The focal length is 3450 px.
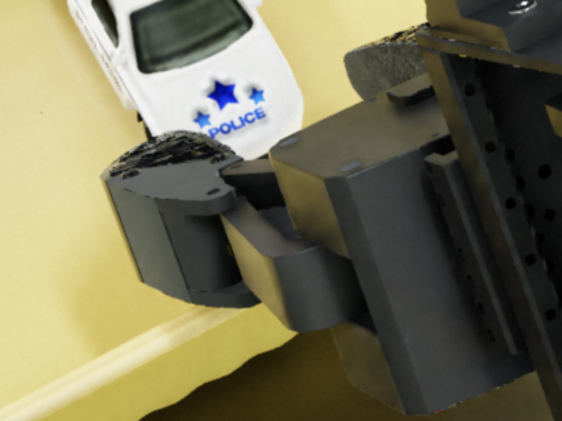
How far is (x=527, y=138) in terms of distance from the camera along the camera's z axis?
0.672 m

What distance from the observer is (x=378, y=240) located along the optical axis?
0.687 m

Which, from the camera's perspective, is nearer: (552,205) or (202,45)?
(552,205)

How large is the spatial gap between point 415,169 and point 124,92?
213mm

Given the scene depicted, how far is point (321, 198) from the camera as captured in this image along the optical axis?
0.693m

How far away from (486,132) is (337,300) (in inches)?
2.69

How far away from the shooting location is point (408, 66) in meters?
0.822

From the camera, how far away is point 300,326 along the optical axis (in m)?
0.715

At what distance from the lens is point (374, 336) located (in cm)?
69.9

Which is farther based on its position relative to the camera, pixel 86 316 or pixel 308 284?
pixel 86 316

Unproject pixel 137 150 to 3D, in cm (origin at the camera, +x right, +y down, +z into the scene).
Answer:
(-3.4, -1.4, 81.9)

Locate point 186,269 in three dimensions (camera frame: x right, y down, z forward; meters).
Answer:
(-0.021, 0.013, 0.769)

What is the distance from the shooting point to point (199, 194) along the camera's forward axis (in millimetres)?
757

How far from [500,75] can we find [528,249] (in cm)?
3.4

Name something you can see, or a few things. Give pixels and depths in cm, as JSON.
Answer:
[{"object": "white police car", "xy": [179, 48], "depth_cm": 88.0}]

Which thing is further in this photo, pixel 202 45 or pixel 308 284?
pixel 202 45

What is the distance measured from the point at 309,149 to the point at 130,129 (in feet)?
0.641

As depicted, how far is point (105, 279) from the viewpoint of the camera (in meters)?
0.878
